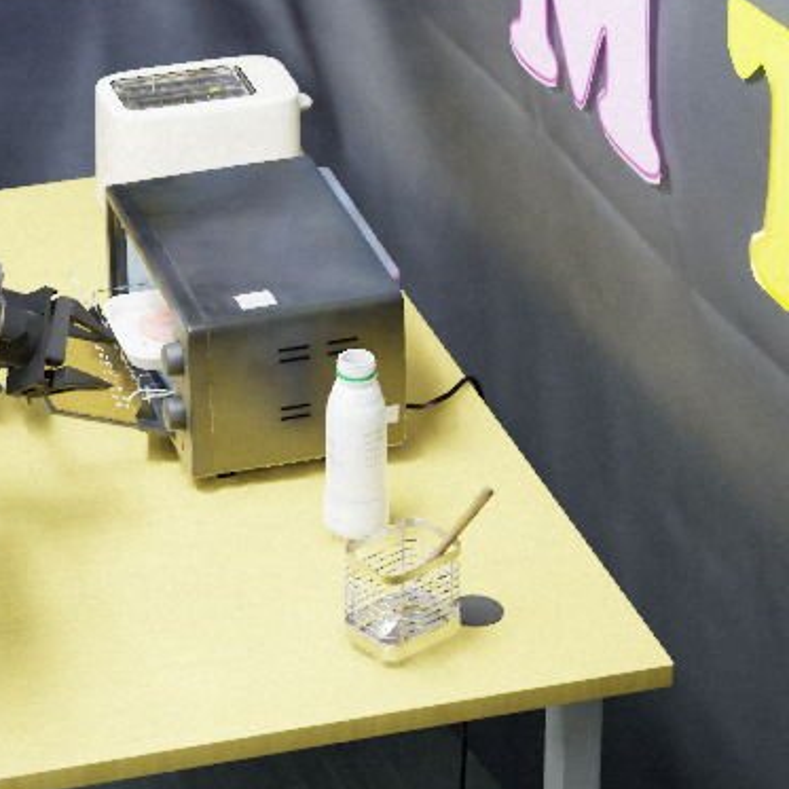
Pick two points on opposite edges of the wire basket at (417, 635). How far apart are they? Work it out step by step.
True size ~ 14.1 cm
Edges: (402, 518), (402, 659)
Size in the image = 659 - 518 = 141 px
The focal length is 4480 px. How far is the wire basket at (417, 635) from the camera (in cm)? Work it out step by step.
Distance = focal length * true size / size in the image = 4480 * 14.1 / 141 = 448.0 cm
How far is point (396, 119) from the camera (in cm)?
518.7
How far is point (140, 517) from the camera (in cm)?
457.0
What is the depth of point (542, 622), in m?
4.363
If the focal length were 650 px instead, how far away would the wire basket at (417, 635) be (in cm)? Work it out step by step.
Distance = focal length * true size / size in the image = 650 * 14.1 / 141 = 65.0 cm
